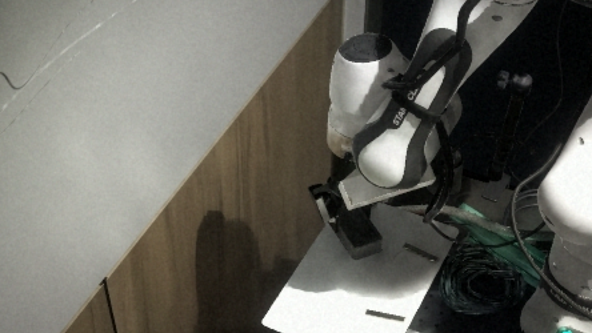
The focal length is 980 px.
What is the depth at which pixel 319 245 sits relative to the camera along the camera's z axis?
5.107ft

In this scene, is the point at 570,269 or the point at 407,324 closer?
the point at 570,269

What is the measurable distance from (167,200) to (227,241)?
34.1 cm

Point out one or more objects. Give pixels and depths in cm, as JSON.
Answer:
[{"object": "cable coil", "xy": [454, 265], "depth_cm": 157.0}, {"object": "dark grey oblong block", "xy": [370, 244], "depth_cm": 148.6}]

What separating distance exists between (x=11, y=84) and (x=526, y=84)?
79.7 cm

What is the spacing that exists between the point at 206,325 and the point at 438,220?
625mm

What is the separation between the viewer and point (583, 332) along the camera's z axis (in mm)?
1326

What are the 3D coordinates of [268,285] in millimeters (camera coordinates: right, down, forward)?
(-65, 285, 2352)

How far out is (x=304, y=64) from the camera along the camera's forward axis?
2.078 metres

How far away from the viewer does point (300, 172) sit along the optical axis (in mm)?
2292

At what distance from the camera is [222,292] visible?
207.0 cm

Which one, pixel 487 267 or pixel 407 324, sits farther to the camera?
pixel 487 267

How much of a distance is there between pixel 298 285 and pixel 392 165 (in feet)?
1.180

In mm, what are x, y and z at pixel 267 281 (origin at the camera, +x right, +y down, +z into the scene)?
(-68, 273, 2332)

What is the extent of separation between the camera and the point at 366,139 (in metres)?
1.222

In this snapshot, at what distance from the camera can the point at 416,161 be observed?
3.967ft

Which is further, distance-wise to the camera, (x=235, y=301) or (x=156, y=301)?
(x=235, y=301)

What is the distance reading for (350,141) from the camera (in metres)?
1.352
